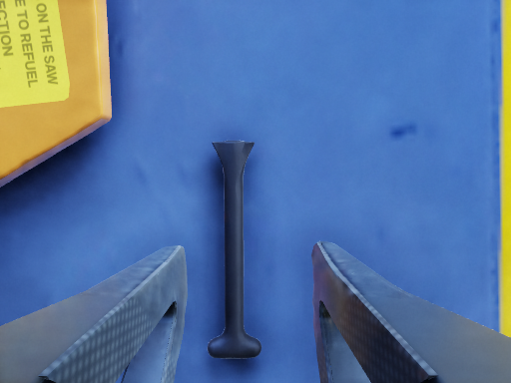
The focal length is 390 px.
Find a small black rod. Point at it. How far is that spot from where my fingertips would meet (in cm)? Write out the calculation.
Where the fingertips would meet: at (249, 263), depth ≈ 9.9 cm
Small black rod: at (234, 337), depth ≈ 10.8 cm
Forward = object depth − fingertip depth = 10.8 − 9.9 = 0.9 cm
Right of the fingertips ≈ -0.4 cm
Down from the fingertips ≈ 2.2 cm
Distance = √(forward² + right² + down²) = √(0.9² + (-0.4)² + 2.2²) = 2.4 cm
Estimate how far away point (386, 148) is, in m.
0.11
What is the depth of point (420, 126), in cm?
11.1
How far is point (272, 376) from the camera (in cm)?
11.6
